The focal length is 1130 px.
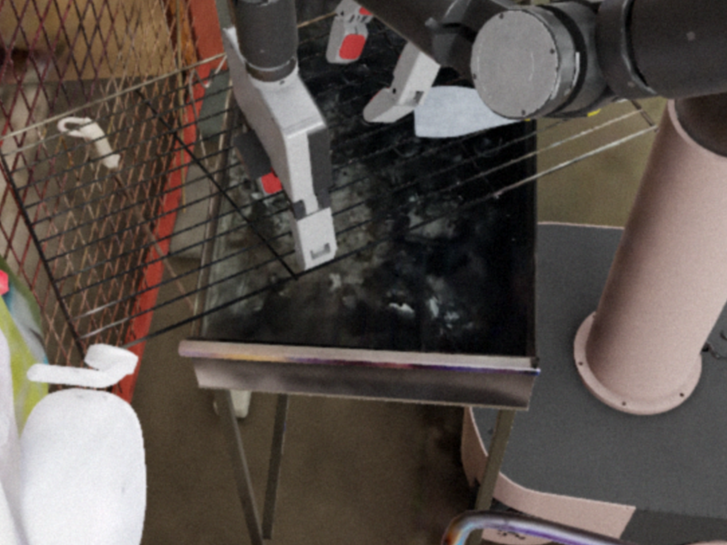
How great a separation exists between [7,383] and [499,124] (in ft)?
2.090

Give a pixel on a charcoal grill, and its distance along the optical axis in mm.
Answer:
(462, 349), 1212 mm

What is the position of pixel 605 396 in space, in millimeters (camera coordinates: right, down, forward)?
(365, 188, 1756)

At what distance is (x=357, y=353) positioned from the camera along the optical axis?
111.2 cm

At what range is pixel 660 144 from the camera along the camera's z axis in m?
1.337

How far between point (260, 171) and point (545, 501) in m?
0.851

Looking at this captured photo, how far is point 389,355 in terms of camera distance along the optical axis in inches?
43.74

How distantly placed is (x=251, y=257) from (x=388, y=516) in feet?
2.649

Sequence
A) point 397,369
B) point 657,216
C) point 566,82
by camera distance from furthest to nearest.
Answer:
point 657,216 > point 397,369 > point 566,82

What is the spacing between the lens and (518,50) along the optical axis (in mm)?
747

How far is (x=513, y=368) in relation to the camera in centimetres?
110.5

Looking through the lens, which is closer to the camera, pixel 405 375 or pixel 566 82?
pixel 566 82

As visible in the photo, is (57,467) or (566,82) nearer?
(566,82)

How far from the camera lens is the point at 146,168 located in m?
2.322

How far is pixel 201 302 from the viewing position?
1206mm

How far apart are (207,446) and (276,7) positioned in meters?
1.242

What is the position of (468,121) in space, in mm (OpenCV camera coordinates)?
(117, -169, 1276)

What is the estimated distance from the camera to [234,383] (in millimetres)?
1201
